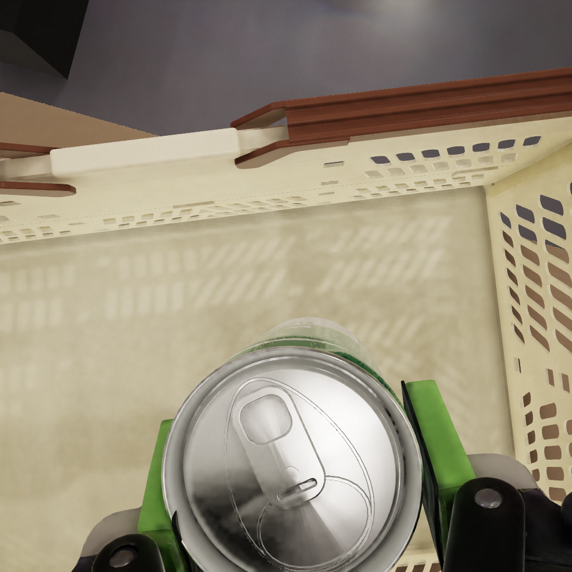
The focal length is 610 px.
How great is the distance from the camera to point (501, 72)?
1295 millimetres

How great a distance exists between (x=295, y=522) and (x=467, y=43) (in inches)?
53.56

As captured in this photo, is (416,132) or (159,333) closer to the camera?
(416,132)

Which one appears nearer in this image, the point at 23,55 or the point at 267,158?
the point at 267,158

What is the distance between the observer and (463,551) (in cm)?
10.0

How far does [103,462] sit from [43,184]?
0.25m

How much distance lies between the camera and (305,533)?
12.2cm

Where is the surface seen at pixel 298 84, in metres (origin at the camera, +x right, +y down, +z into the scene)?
(0.027, -0.435, 1.309)

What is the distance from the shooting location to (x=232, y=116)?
131.3 centimetres

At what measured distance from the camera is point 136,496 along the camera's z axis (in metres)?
0.41

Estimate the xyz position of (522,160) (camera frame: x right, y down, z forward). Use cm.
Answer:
(11.9, -6.4, 30.6)

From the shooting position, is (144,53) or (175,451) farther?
(144,53)

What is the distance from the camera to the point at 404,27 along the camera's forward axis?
1.30 meters

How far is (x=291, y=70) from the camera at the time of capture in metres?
1.31

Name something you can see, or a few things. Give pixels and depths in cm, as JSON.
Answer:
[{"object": "green drink can", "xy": [271, 456], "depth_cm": 12.2}]

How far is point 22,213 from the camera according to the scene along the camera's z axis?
0.29m

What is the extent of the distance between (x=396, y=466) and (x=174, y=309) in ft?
1.01

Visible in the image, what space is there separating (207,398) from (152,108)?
1.29 meters
